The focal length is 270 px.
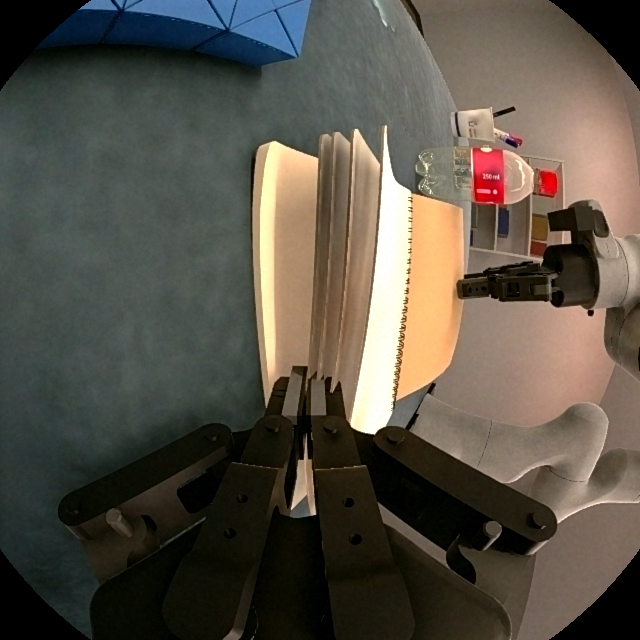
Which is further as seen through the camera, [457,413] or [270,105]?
[457,413]

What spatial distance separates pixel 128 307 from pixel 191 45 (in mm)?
88

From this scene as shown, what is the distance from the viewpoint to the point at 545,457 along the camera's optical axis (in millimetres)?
297

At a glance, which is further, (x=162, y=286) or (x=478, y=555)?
(x=162, y=286)

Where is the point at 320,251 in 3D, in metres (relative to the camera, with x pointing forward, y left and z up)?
(0.091, 0.000, 0.024)

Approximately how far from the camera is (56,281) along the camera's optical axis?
4.6cm

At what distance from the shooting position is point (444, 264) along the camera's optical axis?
9.87 inches

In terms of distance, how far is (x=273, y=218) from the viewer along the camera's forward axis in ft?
0.322

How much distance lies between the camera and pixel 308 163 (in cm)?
10.6

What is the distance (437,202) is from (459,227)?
65 mm

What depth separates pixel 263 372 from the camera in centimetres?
11.6

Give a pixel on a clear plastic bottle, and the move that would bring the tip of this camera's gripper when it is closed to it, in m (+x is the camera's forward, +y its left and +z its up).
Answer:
[494,185], offset (0.072, -0.162, 0.152)

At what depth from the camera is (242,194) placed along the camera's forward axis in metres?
0.090

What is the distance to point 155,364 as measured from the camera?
0.076 meters

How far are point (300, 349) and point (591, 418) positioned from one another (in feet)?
1.634

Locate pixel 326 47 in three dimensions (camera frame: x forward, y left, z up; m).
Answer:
(0.100, -0.004, 0.157)

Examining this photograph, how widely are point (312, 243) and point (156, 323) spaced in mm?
76

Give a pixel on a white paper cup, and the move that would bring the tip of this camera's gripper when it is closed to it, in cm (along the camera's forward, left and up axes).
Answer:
(484, 126), offset (22.0, -30.0, 37.8)

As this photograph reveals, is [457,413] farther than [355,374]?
Yes

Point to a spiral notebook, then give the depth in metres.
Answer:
(365, 308), 0.138 metres
